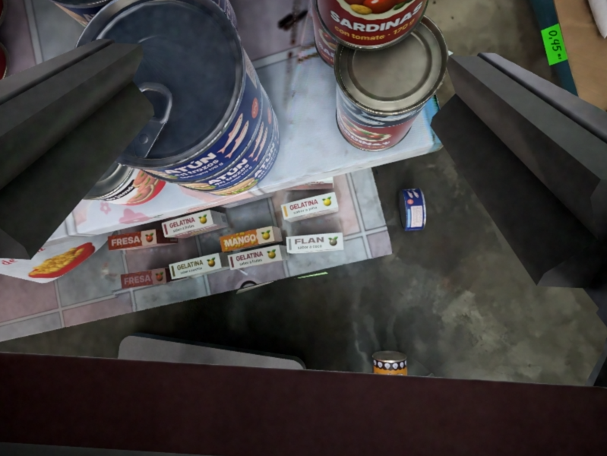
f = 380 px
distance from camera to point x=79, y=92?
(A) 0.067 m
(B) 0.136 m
A
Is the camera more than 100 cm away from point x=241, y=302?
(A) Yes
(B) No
B
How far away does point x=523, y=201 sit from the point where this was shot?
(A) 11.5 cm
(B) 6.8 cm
B
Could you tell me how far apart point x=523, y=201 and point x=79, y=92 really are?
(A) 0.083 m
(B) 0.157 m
A
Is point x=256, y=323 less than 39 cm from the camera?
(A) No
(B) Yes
A
